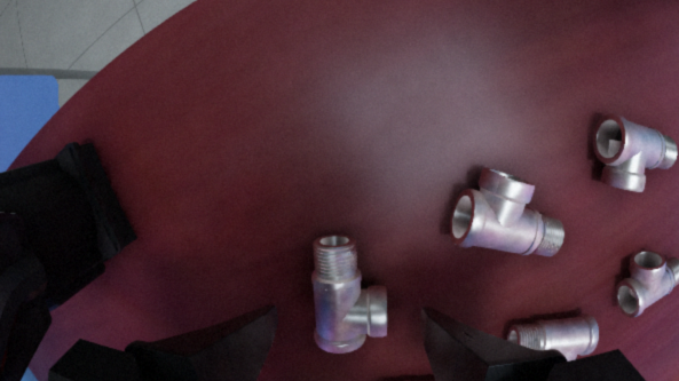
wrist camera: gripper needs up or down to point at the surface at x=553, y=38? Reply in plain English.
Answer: In the wrist camera frame, the gripper points at the surface at x=553, y=38 by going up.
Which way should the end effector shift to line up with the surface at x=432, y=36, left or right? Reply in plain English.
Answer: From the hand's current position, the surface at x=432, y=36 is to the right.
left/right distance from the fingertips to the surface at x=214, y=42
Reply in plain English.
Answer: In the left-right direction, the surface at x=214, y=42 is displaced from the claw by 62 mm to the left.
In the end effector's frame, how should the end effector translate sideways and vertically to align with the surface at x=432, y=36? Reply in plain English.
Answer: The in-plane displacement from the gripper axis to the surface at x=432, y=36 amounts to 38 mm to the right and 129 mm up.
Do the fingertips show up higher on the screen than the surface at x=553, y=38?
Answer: No.
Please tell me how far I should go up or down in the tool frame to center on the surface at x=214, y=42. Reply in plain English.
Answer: In end-effector coordinates, the vertical delta from the gripper's pointing axis to the surface at x=214, y=42 is 129 mm up.
